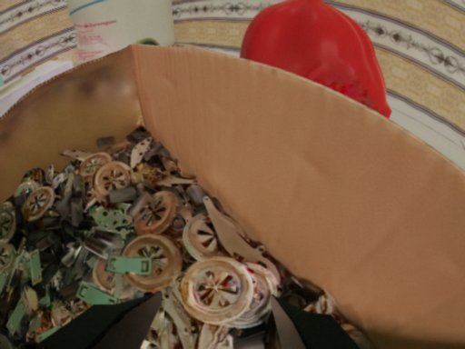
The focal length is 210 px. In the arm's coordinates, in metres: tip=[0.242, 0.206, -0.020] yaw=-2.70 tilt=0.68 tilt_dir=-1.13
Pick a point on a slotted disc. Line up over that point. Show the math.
Slotted disc: at (245, 283)
Going straight down, the gripper lands at: (217, 305)
Error right in the picture ≈ 0.013 m
Error up in the picture ≈ 0.011 m
Picture right, in the arm's axes = (cos(yaw), sin(yaw)) = (cos(-2.70), sin(-2.70)) = (-0.904, -0.427)
Picture up, in the arm's axes = (-sin(yaw), cos(yaw)) = (0.427, -0.904)
Move = error right × picture right + error up × picture up = 0.013 × (-0.904, -0.427) + 0.011 × (0.427, -0.904) = (-0.007, -0.015) m
Target = tip + move = (0.242, 0.206) + (-0.007, -0.015) = (0.235, 0.191) m
Distance to move = √((-0.007)² + (-0.015)²) = 0.017 m
Lined up before moving (within 0.02 m)? 0.017 < 0.02, so yes
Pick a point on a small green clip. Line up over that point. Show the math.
Small green clip: at (84, 292)
Going straight down, the gripper lands at: (217, 305)
Error right in the picture ≈ -0.080 m
Error up in the picture ≈ -0.003 m
Picture right, in the arm's axes = (cos(yaw), sin(yaw)) = (cos(-2.70), sin(-2.70)) = (-0.904, -0.427)
Picture up, in the arm's axes = (-sin(yaw), cos(yaw)) = (0.427, -0.904)
Move = error right × picture right + error up × picture up = -0.080 × (-0.904, -0.427) + (-0.003) × (0.427, -0.904) = (0.071, 0.037) m
Target = tip + move = (0.242, 0.206) + (0.071, 0.037) = (0.313, 0.243) m
Distance to move = √(0.071² + 0.037²) = 0.080 m
Lined up before moving (within 0.02 m)? 0.080 ≥ 0.02, so no
